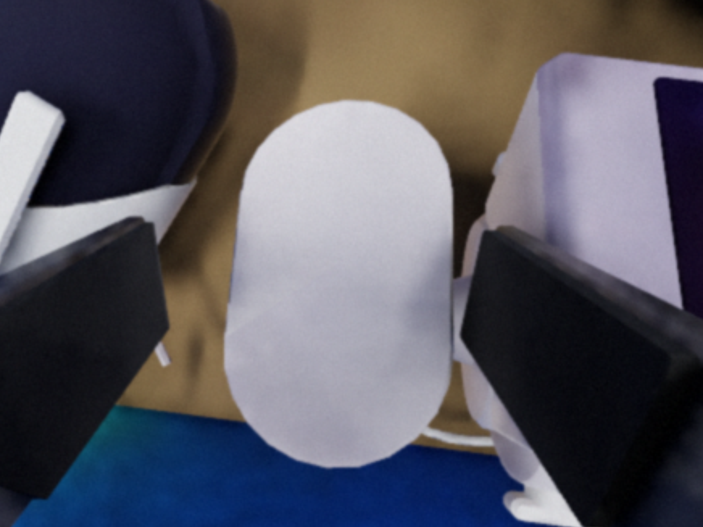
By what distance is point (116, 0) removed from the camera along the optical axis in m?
0.131

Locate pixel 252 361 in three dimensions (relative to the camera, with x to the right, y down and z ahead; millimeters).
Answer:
(-27, 26, 95)

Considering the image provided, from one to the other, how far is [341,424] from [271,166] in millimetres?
74

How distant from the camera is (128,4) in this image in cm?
13.4

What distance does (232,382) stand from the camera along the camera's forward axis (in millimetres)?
94

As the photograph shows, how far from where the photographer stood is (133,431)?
0.852 ft

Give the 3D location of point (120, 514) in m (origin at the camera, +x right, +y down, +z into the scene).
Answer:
(-0.131, 0.143, 0.187)

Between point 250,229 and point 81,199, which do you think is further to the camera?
point 81,199

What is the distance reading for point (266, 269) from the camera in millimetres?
103

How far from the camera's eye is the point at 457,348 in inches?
6.35

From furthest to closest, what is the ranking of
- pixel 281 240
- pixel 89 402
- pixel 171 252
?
pixel 171 252 → pixel 281 240 → pixel 89 402

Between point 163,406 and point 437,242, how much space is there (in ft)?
0.914

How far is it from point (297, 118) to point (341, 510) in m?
0.201

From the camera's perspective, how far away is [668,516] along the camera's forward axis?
4.6cm

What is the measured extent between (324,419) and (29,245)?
0.480 feet

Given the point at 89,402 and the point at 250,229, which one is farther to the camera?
the point at 250,229

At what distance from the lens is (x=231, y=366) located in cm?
9.5

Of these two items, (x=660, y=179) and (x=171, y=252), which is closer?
(x=660, y=179)

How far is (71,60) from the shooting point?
12.8cm

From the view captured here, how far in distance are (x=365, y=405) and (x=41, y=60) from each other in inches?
6.11

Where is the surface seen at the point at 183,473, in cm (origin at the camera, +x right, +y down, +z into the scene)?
(-11.0, 13.6, 22.1)

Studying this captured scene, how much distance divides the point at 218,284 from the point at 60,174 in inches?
5.09

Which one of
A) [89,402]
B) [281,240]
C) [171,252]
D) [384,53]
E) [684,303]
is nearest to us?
[89,402]
